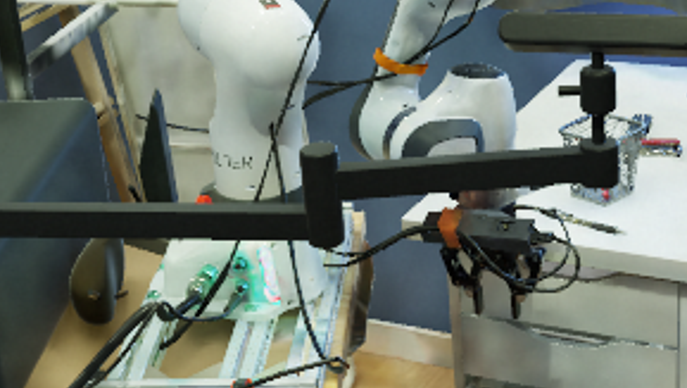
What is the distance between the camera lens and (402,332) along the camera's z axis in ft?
10.355

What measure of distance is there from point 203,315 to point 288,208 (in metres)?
0.423

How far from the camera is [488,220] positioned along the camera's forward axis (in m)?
1.793

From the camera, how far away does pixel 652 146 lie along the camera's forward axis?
88.93 inches

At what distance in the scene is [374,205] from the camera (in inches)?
121.08

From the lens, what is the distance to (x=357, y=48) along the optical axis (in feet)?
9.639

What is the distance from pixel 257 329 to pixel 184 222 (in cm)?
36.5

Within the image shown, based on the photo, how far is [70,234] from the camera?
137.0 cm

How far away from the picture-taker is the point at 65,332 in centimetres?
178.5

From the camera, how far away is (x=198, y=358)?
170.1 cm

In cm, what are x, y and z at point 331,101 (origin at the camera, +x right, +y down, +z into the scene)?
(-2.6, -19.7, 302.0)

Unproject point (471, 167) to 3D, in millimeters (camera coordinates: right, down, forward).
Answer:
(115, -24, 1288)

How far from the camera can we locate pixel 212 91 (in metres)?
2.895

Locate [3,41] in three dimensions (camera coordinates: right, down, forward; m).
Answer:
(-0.479, -0.215, 1.982)
